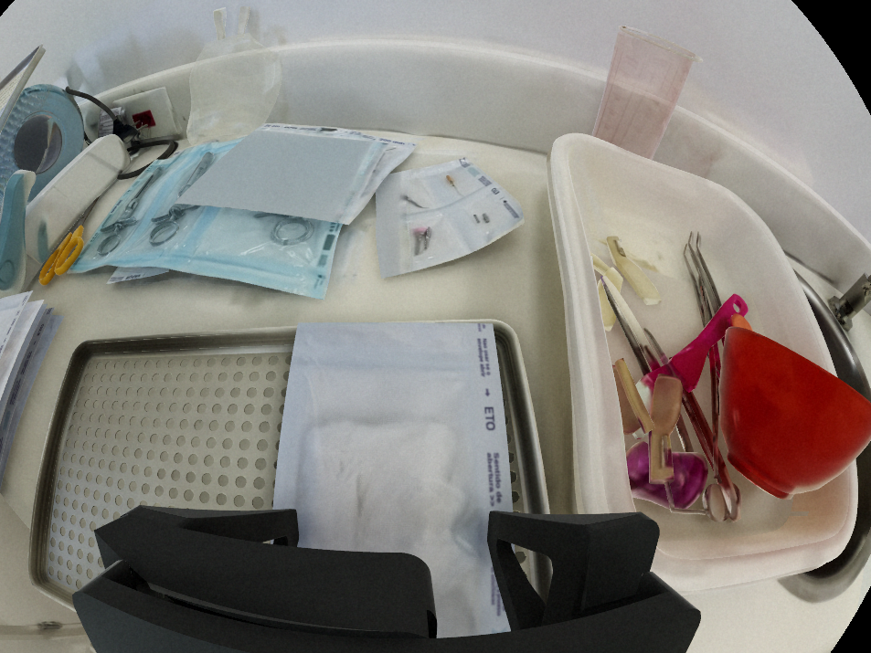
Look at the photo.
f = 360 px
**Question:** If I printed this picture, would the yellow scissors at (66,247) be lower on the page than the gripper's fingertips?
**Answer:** no

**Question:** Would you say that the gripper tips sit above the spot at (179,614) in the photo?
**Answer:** yes

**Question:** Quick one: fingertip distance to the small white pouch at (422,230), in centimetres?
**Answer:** 19.6 centimeters

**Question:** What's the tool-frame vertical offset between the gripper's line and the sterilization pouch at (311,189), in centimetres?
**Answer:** 19.7 centimeters up

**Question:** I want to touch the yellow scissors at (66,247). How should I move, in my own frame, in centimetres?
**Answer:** 35.6 centimeters left, 18.2 centimeters up, 12.1 centimeters forward

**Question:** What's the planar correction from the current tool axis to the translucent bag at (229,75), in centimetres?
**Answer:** 18.7 centimeters left, 37.6 centimeters up

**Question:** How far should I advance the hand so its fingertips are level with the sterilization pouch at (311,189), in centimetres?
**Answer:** 12.0 centimeters

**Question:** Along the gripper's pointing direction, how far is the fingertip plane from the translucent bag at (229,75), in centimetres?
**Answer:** 14.8 centimeters

